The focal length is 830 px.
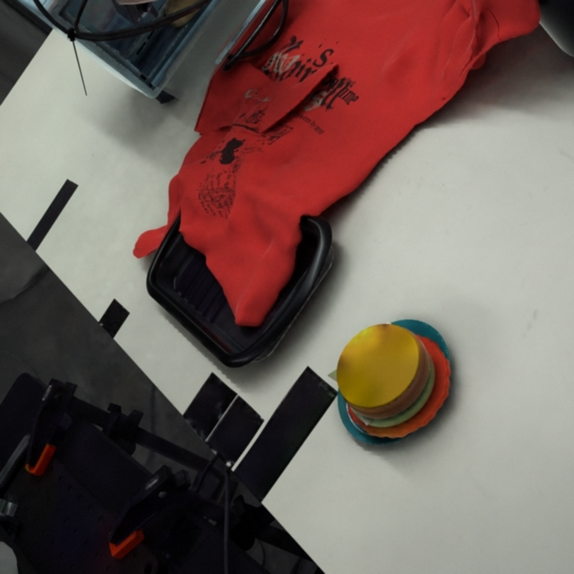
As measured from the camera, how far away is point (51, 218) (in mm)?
1195

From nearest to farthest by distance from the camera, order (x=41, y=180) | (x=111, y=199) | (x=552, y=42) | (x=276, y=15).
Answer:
(x=552, y=42) → (x=276, y=15) → (x=111, y=199) → (x=41, y=180)

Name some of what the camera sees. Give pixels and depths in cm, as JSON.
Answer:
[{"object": "yellow disc", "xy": [393, 366], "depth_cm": 56.6}, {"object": "brown disc", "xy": [403, 398], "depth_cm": 55.2}]

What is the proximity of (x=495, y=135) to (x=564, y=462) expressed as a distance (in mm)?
285

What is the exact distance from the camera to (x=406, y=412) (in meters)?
0.564

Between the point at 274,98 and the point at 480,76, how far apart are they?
0.260 m

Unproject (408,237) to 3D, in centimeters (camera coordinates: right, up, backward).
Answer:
(10.1, 4.1, -68.3)

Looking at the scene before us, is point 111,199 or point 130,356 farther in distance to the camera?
point 111,199

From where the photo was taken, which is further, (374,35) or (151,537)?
(374,35)

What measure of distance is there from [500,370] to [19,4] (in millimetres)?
2569

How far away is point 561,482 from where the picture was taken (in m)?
0.498

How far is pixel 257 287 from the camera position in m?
0.751

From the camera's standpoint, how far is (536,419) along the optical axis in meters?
0.528

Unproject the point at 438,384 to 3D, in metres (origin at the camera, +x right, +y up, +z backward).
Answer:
(0.105, -0.067, -0.571)

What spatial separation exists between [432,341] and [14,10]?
99.35 inches

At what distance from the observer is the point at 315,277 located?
0.694 meters

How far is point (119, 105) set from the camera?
1.224 meters

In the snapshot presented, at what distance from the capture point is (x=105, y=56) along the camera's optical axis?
3.345ft
